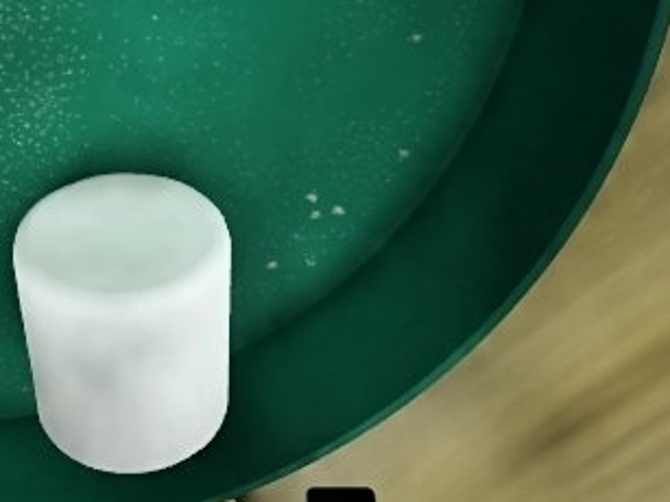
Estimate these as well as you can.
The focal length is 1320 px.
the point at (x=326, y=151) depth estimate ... 18 centimeters
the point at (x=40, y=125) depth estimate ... 17 centimeters
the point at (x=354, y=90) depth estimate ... 17 centimeters
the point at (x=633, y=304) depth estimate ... 21 centimeters
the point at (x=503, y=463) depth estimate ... 23 centimeters
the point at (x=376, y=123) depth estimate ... 18 centimeters
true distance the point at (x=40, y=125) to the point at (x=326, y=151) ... 4 centimeters
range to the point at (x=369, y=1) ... 16 centimeters
